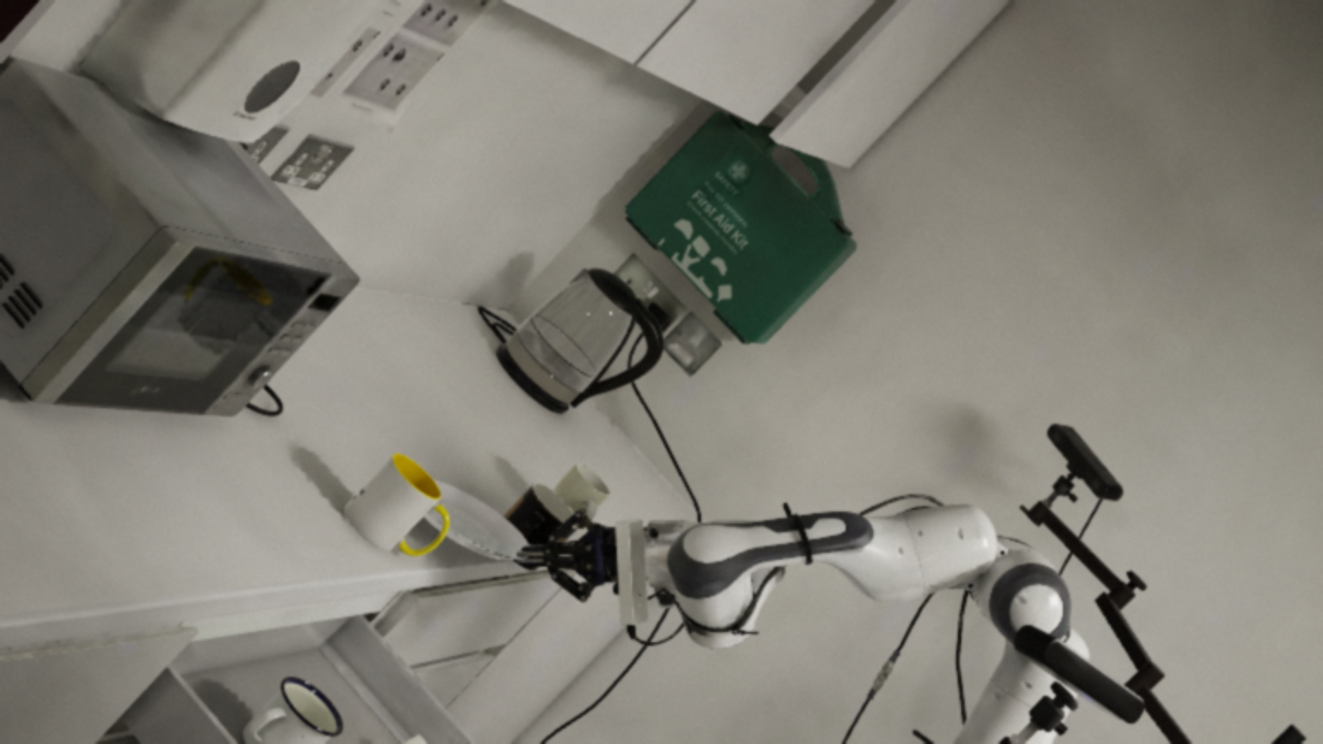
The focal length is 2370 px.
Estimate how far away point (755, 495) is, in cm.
424.3
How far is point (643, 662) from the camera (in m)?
4.299
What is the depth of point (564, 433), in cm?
404.1
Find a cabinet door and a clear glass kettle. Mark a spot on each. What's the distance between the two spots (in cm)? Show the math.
Cabinet door: pixel (853, 104), depth ≈ 381.8 cm
Clear glass kettle: pixel (545, 345), depth ≈ 404.3 cm
Gap across the image ≈ 63.9 cm
Depth gap = 404.3 - 381.8 = 22.5 cm
Straight-line distance = √(gap across the image² + depth gap²) = √(63.9² + 22.5²) = 67.7 cm
